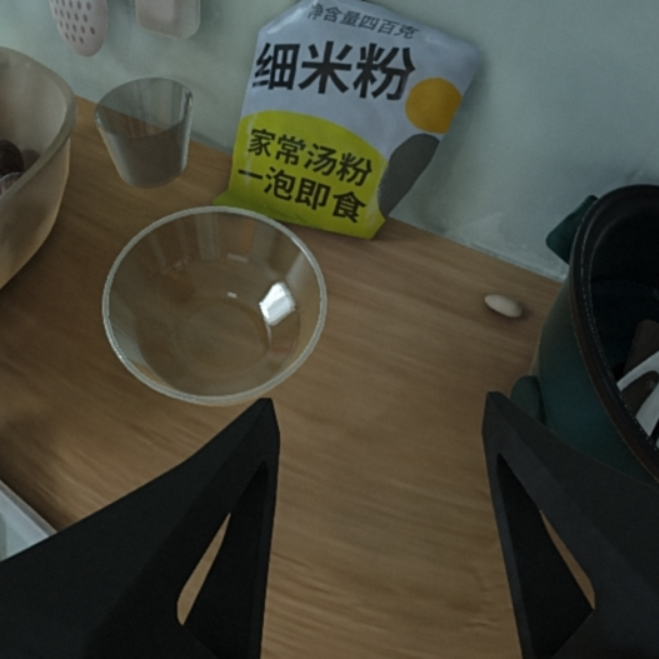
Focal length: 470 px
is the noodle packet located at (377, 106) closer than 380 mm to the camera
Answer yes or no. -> Yes.
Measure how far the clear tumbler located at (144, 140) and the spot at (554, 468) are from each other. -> 321 mm.
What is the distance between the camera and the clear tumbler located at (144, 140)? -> 294 mm.
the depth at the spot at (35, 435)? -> 246 mm.
